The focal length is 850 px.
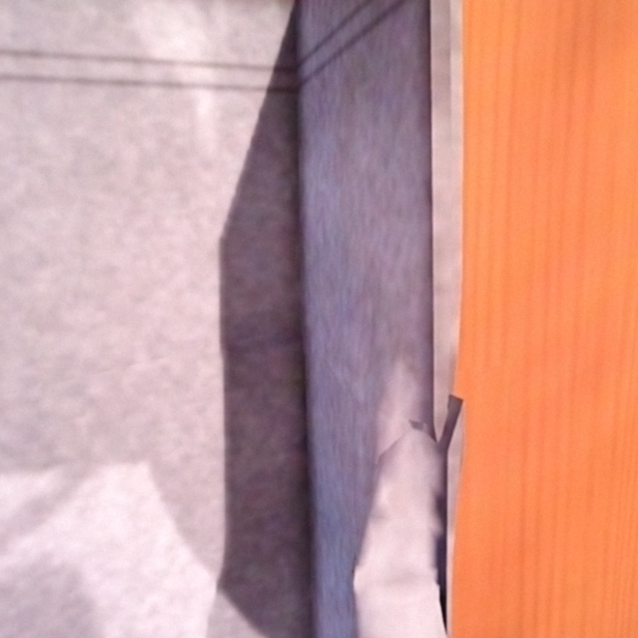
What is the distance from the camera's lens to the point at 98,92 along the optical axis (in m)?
0.153

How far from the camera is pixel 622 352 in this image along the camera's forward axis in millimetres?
236

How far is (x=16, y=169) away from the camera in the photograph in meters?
0.148

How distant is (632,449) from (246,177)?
0.476 feet

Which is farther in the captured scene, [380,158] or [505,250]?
[505,250]

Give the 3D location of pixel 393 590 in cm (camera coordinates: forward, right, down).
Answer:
(10.0, 0.9, 3.2)

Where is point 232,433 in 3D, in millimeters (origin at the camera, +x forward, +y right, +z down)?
(170, -17, 23)

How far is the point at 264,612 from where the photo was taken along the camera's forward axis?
177 millimetres

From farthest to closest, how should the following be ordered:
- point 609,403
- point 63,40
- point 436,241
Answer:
point 609,403, point 63,40, point 436,241

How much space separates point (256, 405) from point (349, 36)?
7.5 centimetres

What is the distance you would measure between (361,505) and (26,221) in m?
0.078

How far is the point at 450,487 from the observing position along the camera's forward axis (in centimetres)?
10.0

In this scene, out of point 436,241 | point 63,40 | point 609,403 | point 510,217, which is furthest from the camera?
point 609,403

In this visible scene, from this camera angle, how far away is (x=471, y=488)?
0.213m

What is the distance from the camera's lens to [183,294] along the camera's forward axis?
16.4cm

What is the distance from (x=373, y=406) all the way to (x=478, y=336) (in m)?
0.099

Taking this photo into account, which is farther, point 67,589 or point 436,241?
point 67,589

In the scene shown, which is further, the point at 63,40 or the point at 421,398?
the point at 63,40

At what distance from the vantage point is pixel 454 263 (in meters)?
0.103

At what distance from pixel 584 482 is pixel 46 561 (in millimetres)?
145

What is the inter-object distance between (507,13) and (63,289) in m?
0.125

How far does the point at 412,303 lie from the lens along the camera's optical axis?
0.357 ft

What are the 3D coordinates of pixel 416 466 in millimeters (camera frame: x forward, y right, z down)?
(105, 12, 18)
